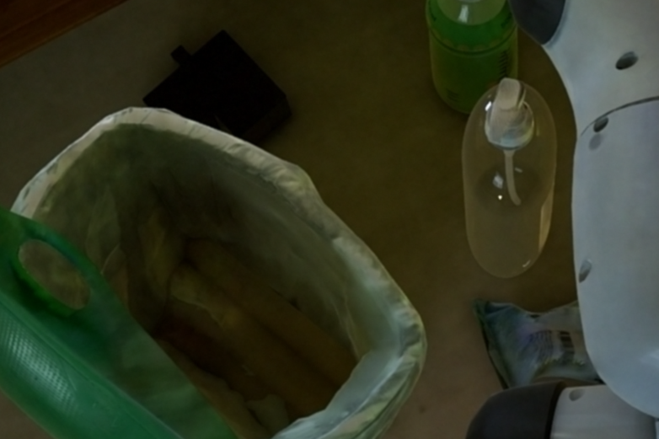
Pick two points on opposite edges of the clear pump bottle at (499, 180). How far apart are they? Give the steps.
Physical size ≈ 6.5 cm
Edges: (463, 179), (554, 182)
Size in pixels = sqrt((554 - 463)^2 + (182 - 179)^2) = 91 px
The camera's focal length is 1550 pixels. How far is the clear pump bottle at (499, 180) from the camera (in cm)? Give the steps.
Depth = focal length * physical size / size in pixels = 1550 * 6.5 / 91 = 110.7 cm
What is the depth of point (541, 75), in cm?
125.1
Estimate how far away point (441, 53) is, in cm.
115.2
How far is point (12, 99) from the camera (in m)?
1.307
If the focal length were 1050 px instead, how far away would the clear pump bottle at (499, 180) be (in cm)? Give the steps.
Depth = focal length * physical size / size in pixels = 1050 * 6.5 / 91 = 75.0 cm
